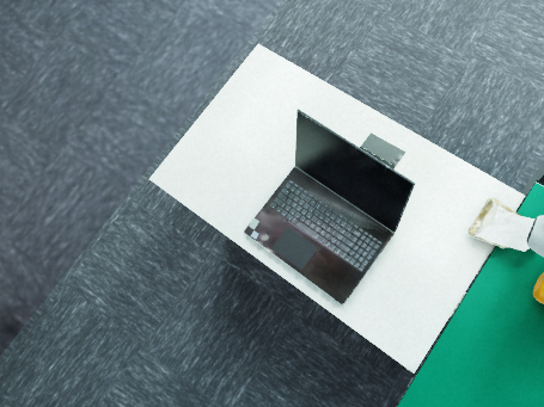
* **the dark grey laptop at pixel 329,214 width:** 0.4 metres
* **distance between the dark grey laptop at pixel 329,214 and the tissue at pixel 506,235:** 0.5 metres
